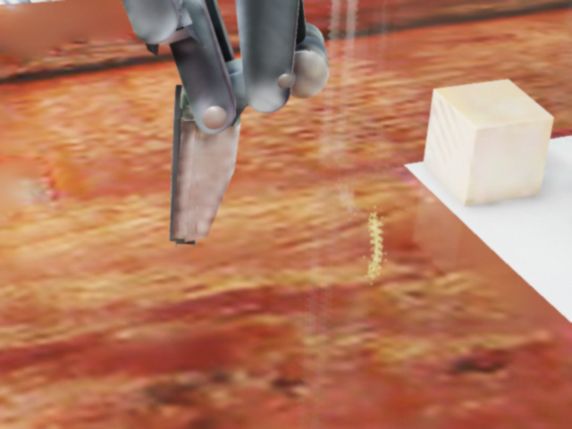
**Question:** For a two-finger grasp, how wide is the wooden block? (in cm) Round it.
**Answer:** 4 centimeters

**Question:** Estimate depth: the wooden block. (in cm) Round it.
**Answer:** 48 centimeters

